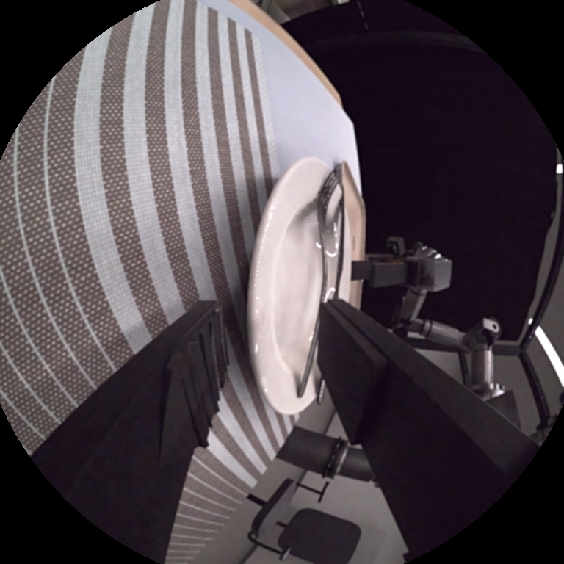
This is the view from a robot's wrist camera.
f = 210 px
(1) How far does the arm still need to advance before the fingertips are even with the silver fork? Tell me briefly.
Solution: 3.8 inches ahead.
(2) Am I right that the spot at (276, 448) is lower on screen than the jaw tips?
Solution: Yes.
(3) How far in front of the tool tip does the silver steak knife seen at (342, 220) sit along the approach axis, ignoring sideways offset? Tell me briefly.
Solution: 4.9 inches in the pointing direction.
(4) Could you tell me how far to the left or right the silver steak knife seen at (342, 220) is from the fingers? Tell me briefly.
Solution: Around 2.8 inches right.
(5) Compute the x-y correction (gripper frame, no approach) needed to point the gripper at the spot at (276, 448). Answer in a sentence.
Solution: It's 0.1 inches right and 8.0 inches down in the gripper's frame.
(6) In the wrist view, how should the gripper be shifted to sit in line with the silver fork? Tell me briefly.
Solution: The offset is 1.8 inches right and 2.7 inches up.
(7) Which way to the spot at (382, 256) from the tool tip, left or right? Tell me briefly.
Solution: Right for the spot at (382, 256).
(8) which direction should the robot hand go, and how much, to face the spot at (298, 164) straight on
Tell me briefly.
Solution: 0.6 inches right and 3.2 inches up, roughly.
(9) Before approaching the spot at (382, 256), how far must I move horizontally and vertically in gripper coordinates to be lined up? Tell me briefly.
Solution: Go 7.5 inches right and 0.8 inches up.
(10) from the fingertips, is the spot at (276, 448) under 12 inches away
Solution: yes
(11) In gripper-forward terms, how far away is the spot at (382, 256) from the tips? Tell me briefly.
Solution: Estimated 9.5 inches.
